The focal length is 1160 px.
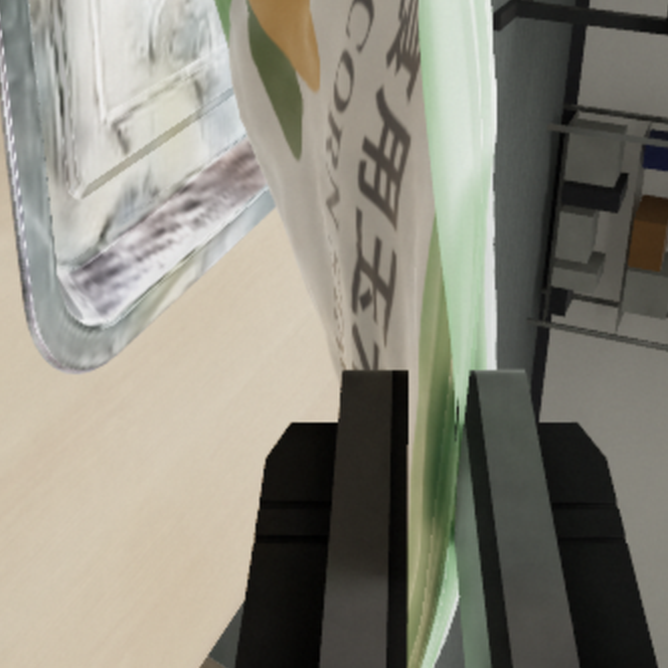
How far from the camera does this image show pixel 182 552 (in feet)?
2.242

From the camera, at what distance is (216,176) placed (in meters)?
0.370

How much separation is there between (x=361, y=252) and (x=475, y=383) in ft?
0.147

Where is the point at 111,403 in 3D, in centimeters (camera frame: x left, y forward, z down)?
(10.5, 56.3, 3.2)

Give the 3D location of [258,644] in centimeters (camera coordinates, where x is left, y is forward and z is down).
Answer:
(0.6, 9.6, 2.5)

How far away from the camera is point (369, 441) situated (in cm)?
10.8

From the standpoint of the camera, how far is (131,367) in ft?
1.886

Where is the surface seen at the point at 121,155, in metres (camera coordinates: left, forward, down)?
(0.059, 0.321, -0.050)

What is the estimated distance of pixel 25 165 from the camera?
0.257 meters

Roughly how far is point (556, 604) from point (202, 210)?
27.6 cm

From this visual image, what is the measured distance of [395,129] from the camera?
0.457ft

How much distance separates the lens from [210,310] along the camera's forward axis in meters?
0.649

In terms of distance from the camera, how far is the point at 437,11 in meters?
0.074

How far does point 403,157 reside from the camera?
0.138 m

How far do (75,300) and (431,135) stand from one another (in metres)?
0.239
